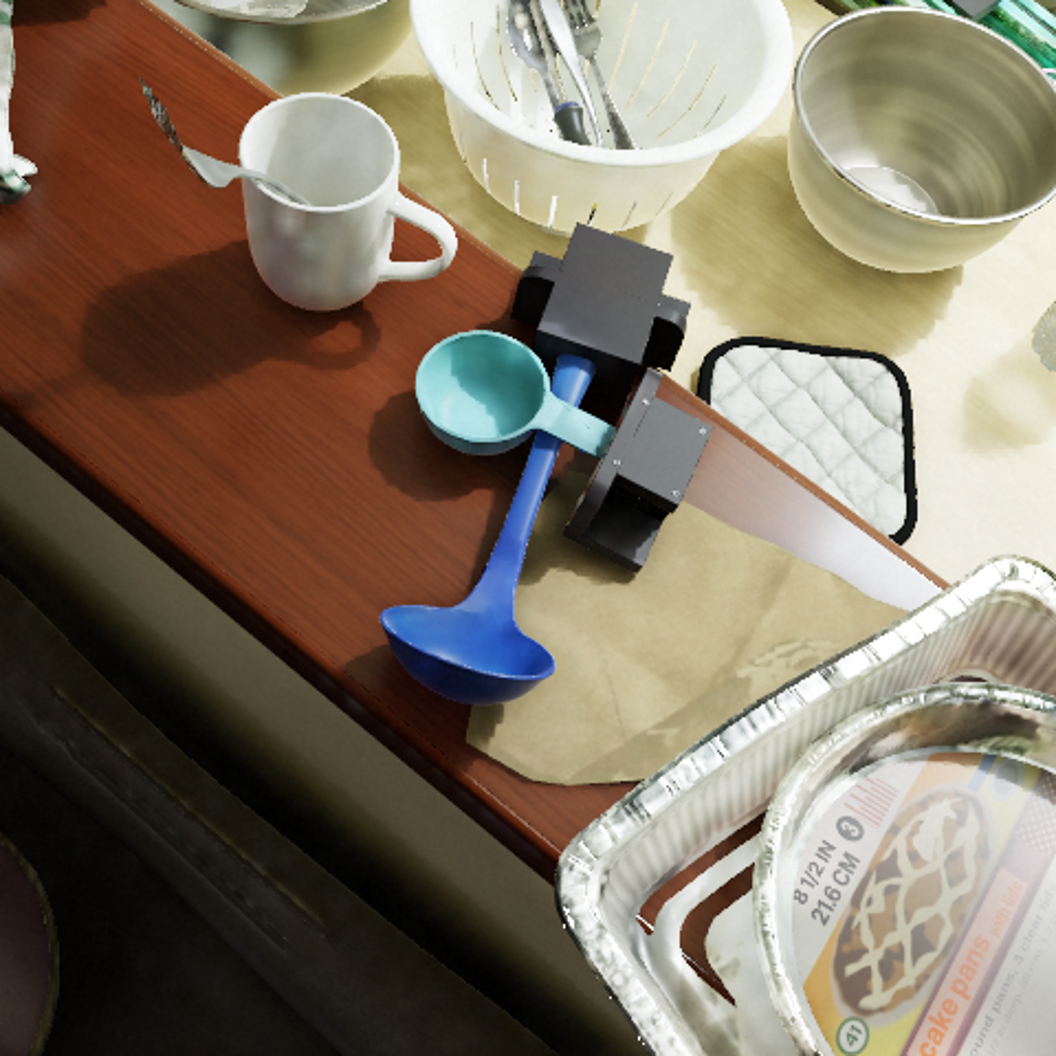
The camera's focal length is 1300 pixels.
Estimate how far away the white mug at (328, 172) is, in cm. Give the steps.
Actual span ≈ 11.0 cm
Opposite edges: (301, 94), (369, 292)
Apparent span = √((369 − 301)² + (292 − 94)²) = 209 px
Distance = focal length × actual span ÷ apparent span = 1300 × 11.0 ÷ 209 = 68.4 cm
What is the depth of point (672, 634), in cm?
68.4
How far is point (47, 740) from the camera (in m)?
1.090
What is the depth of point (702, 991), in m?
0.605
